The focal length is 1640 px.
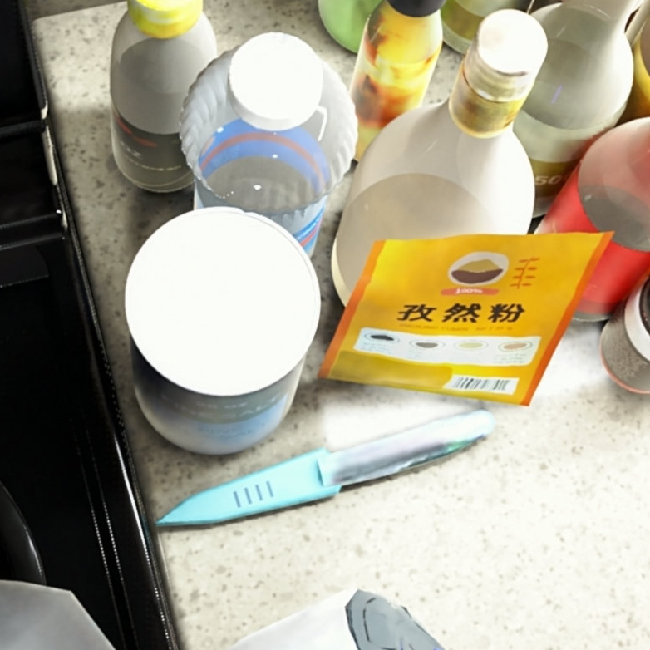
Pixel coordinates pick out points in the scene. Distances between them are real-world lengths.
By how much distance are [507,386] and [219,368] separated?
0.194 meters

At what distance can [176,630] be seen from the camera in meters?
0.845

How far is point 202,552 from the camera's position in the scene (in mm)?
854

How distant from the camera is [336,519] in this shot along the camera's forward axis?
866 mm

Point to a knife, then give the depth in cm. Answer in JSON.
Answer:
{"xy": [434, 436], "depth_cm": 86.8}

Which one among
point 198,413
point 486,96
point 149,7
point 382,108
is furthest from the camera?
point 382,108

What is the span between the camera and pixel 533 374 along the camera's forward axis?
2.829 feet

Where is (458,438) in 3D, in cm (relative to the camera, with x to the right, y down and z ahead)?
(7.1, 6.0, 87.0)

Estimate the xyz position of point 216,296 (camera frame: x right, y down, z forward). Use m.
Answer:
(-0.050, -0.013, 0.752)

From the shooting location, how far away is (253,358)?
29.34 inches

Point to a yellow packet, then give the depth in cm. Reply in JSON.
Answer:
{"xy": [514, 285], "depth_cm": 78.6}

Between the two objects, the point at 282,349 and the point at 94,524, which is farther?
the point at 94,524

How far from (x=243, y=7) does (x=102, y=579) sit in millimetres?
346

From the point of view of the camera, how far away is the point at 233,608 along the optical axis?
2.781 feet

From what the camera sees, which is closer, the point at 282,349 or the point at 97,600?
the point at 282,349

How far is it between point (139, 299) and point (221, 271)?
4.0cm

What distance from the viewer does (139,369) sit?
0.789 meters

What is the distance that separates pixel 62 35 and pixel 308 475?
0.290m

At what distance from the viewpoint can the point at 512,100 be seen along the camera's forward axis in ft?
2.161

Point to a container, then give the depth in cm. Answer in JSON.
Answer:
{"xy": [187, 297], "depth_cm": 75.0}
